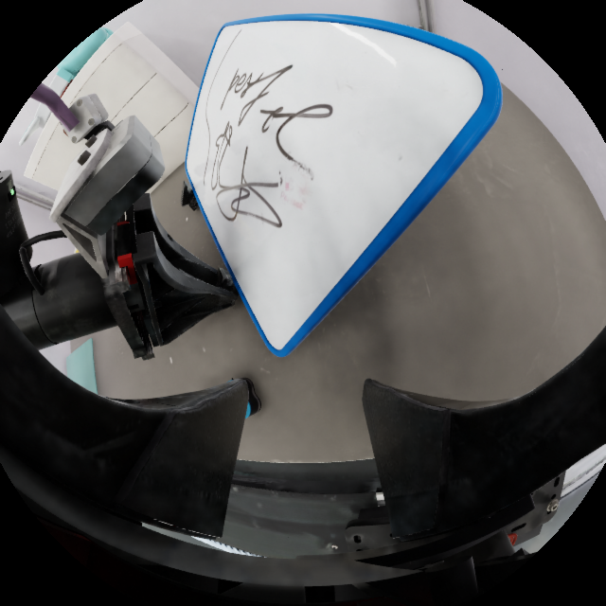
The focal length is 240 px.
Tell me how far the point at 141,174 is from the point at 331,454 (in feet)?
0.734

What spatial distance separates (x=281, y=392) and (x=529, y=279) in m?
0.241

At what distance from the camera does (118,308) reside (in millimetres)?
101

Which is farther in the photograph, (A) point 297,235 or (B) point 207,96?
(B) point 207,96

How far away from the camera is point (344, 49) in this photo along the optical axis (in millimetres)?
59

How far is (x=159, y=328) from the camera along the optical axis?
0.151 m

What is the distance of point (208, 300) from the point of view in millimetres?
189

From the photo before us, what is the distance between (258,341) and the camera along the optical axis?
0.698 feet

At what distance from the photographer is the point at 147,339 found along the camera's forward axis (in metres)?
0.151

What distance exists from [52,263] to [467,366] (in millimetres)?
300

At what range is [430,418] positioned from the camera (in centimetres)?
5.1

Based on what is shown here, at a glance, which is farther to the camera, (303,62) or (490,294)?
(490,294)

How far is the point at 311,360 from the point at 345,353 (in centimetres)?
2.9

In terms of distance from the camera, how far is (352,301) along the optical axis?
18.8cm

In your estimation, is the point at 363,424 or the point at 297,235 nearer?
the point at 297,235

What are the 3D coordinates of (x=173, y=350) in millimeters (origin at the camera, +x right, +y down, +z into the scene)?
(-157, 58, 253)

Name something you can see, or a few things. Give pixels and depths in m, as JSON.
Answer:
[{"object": "whiteboard", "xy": [319, 101], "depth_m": 0.081}]

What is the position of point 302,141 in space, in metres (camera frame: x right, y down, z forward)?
(0.000, -0.079, 0.097)
